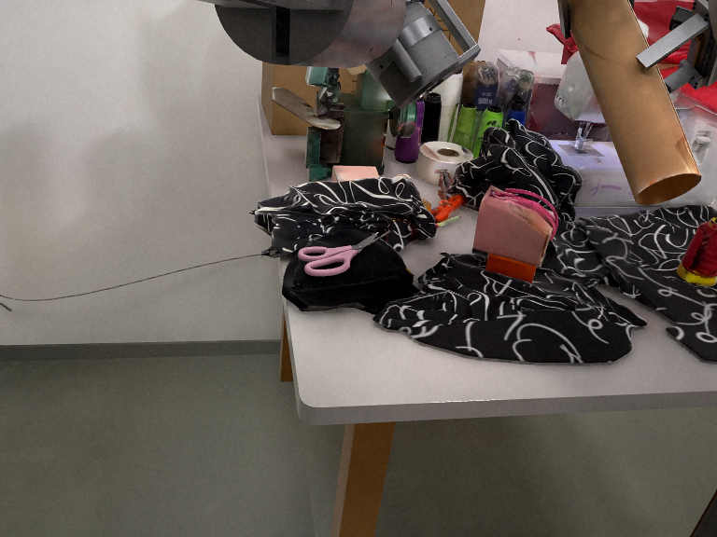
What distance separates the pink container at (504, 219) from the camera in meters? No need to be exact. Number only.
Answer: 0.93
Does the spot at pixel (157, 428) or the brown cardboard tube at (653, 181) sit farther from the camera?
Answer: spot at pixel (157, 428)
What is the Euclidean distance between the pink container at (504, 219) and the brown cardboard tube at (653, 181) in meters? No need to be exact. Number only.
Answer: 0.21
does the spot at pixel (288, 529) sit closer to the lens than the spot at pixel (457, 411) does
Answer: Nope
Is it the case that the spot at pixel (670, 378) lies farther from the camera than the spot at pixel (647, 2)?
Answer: Nope
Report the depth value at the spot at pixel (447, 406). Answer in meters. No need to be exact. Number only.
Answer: 0.79
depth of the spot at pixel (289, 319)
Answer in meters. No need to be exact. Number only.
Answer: 0.88
